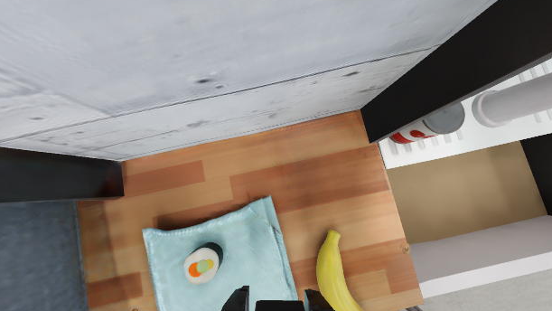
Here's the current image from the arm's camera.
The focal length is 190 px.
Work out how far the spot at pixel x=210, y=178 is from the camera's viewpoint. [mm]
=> 238 mm
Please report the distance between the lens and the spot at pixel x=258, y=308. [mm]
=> 100 mm
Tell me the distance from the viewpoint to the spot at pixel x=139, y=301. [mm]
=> 219 mm
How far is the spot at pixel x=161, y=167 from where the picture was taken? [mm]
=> 239 mm
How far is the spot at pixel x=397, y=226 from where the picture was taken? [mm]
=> 235 mm
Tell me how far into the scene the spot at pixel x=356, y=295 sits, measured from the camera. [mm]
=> 224 mm
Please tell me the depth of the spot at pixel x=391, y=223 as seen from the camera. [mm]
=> 235 mm
